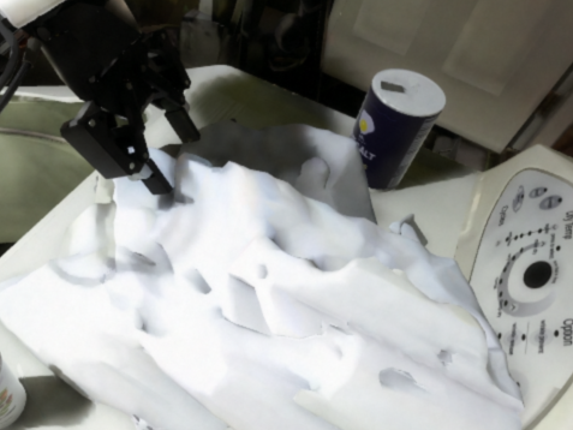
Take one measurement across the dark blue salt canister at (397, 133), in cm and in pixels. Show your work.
True span: about 8.4 cm
Edges: (359, 110), (420, 147)
Span in the image = sqrt((420 - 359)^2 + (147 - 110)^2) = 71 px
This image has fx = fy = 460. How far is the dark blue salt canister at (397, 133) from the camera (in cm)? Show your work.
Distance = focal length * true span / span in the image = 460 * 8.4 / 71 = 54.4 cm
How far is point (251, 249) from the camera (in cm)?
35.1
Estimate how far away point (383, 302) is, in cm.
32.8
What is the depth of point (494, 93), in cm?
166.6
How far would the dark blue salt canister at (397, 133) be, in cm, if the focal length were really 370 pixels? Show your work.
Distance = focal length * true span / span in the image = 370 * 8.4 / 71 = 43.8 cm
